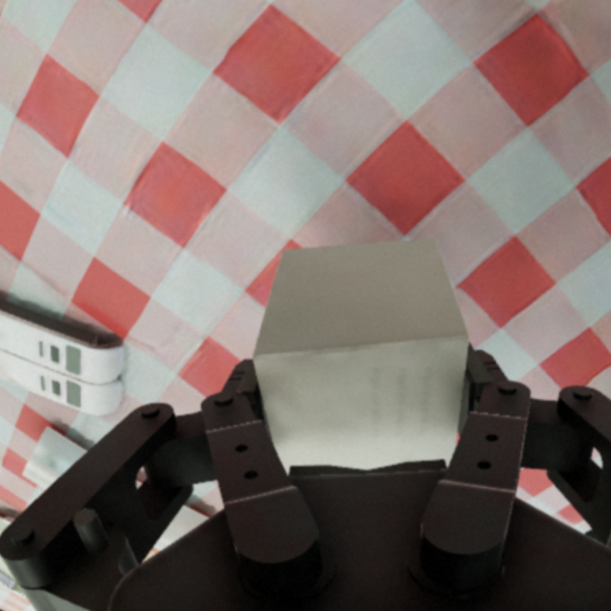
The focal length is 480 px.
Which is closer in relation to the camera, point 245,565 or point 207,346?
point 245,565

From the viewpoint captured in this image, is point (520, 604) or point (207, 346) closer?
point (520, 604)

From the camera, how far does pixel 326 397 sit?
0.404ft

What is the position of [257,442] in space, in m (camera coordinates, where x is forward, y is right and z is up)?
(0.089, -0.010, -0.026)

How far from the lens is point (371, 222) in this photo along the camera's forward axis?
8.90 inches

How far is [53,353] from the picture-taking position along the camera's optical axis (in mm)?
265

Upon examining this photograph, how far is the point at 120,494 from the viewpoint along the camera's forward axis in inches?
3.55

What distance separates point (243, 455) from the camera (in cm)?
8.5

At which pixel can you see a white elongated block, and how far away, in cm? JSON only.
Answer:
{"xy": [56, 350], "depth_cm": 26.4}

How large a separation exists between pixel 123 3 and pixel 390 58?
12.4cm

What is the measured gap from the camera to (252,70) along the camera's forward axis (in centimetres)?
19.1

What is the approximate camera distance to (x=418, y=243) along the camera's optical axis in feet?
0.52

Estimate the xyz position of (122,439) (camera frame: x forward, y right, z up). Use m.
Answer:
(0.102, -0.043, -0.030)

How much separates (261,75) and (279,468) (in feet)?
0.56

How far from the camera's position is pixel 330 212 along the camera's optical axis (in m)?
0.23

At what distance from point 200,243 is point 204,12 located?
0.11m

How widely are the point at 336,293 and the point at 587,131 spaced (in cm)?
15.4

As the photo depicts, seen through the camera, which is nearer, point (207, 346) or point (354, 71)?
point (354, 71)
